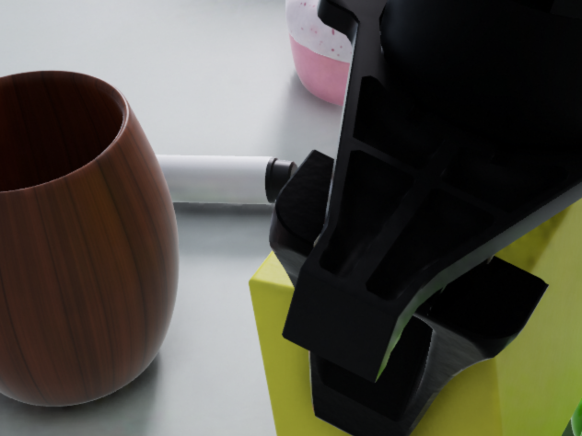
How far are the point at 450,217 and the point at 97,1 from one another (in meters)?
0.422

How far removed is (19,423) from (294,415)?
5.39 inches

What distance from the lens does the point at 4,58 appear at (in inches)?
29.49

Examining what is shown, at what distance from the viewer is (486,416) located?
0.433m

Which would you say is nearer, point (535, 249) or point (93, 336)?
point (535, 249)

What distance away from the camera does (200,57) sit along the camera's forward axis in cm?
73.0

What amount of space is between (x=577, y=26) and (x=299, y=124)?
32.2cm

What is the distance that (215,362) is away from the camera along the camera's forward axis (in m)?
0.584

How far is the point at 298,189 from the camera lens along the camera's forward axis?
0.399 metres

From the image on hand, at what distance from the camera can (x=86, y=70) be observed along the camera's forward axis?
0.733 metres

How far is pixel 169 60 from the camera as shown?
731mm

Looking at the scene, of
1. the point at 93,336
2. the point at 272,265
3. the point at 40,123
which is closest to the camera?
the point at 272,265

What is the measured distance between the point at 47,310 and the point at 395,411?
0.452 feet

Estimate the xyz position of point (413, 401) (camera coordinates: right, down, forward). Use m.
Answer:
(0.027, 0.040, 0.427)

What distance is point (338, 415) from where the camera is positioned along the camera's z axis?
446mm

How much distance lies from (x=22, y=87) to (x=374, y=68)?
0.668 feet

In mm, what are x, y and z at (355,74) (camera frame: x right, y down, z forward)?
(13, -29, 394)

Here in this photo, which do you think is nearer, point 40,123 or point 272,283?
point 272,283

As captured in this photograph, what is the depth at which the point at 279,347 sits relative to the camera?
45.1 centimetres

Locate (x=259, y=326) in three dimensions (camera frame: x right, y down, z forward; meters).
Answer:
(-0.007, 0.025, 0.450)

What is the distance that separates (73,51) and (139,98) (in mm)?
48

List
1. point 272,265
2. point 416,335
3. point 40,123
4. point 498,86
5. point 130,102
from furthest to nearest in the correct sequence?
point 130,102 → point 40,123 → point 272,265 → point 416,335 → point 498,86

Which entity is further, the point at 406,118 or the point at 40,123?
the point at 40,123
